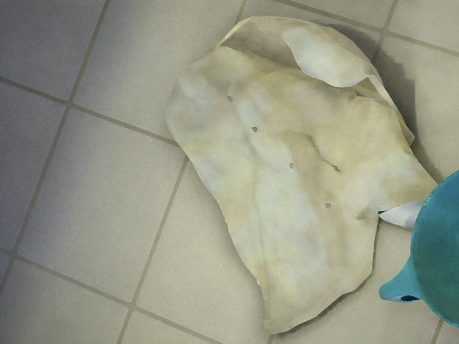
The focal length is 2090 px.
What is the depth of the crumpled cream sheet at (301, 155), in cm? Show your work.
Physical size ≈ 18.9 cm
Opposite edges: (238, 22), (362, 281)
Size in the image = √((362 − 238)² + (281 − 22)²) = 287 px
Depth = focal length × physical size / size in the image = 2090 × 18.9 / 287 = 137.6 cm
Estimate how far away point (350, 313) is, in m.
1.291
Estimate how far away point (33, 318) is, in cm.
142.2
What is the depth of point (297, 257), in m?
1.302
